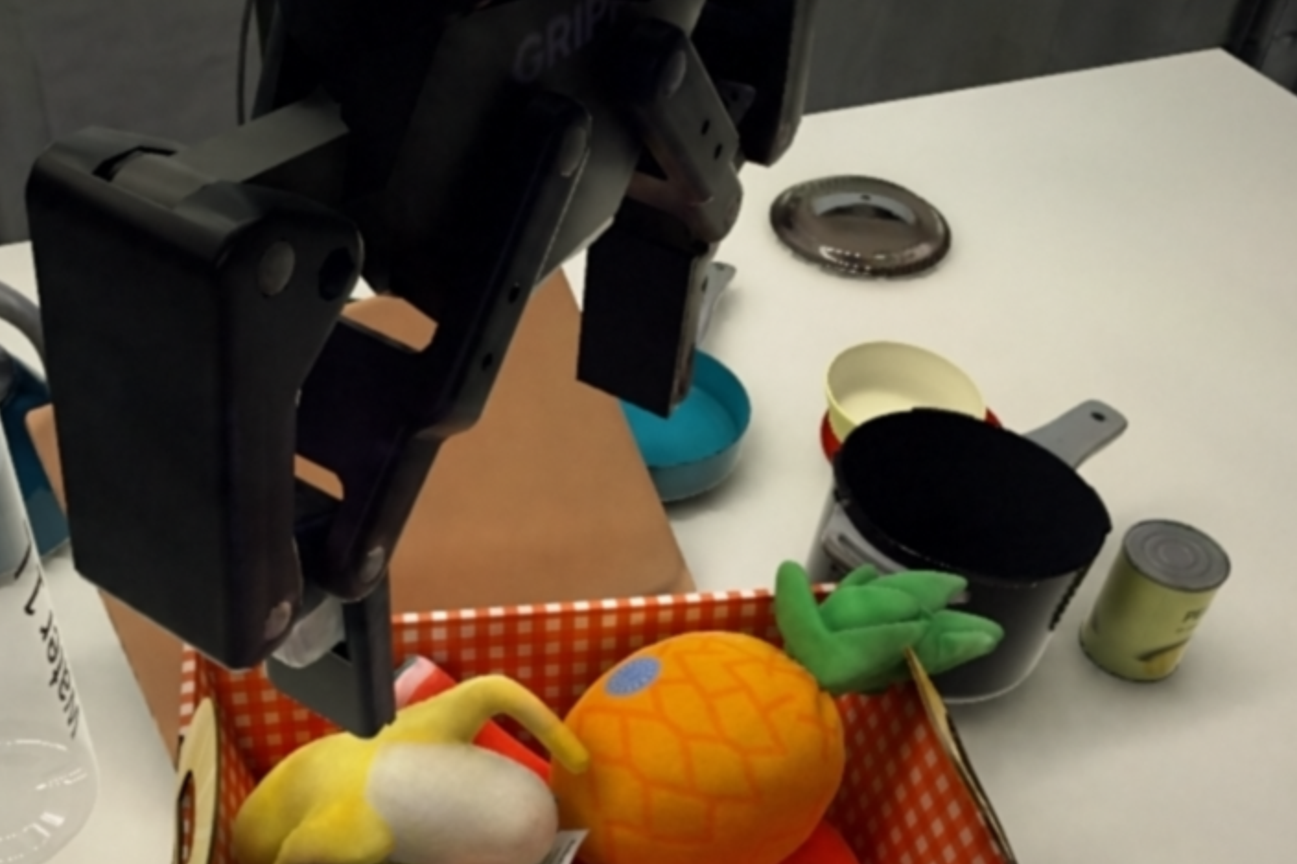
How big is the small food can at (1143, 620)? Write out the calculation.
Physical span ≈ 7.5 cm
Endpoints: (1115, 677), (1191, 525)
Span in pixels = √((1191 − 1115)² + (677 − 525)²) = 170 px
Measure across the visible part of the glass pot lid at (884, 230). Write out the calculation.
Physical span ≈ 11.5 cm
Endpoints: (772, 203), (950, 247)
Span in pixels = √((950 − 772)² + (247 − 203)²) = 183 px
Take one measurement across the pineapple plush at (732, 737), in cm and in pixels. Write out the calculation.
Physical span ≈ 8.1 cm
Endpoints: (658, 643), (808, 835)
Span in pixels = √((808 − 658)² + (835 − 643)²) = 244 px
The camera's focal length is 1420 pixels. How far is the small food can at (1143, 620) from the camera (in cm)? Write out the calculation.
Distance = focal length × physical span / span in pixels = 1420 × 7.5 / 170 = 62.6 cm
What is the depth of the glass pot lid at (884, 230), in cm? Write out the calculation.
Distance = focal length × physical span / span in pixels = 1420 × 11.5 / 183 = 89.2 cm
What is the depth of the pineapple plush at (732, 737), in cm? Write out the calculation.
Distance = focal length × physical span / span in pixels = 1420 × 8.1 / 244 = 47.1 cm
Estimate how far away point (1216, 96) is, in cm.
105.0
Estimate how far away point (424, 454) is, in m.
0.182
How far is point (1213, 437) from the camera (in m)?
0.762
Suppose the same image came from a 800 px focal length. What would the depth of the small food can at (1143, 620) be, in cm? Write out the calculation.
Distance = focal length × physical span / span in pixels = 800 × 7.5 / 170 = 35.3 cm
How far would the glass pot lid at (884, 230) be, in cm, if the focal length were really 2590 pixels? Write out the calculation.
Distance = focal length × physical span / span in pixels = 2590 × 11.5 / 183 = 162.8 cm
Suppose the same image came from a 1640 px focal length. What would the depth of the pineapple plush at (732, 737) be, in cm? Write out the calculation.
Distance = focal length × physical span / span in pixels = 1640 × 8.1 / 244 = 54.4 cm
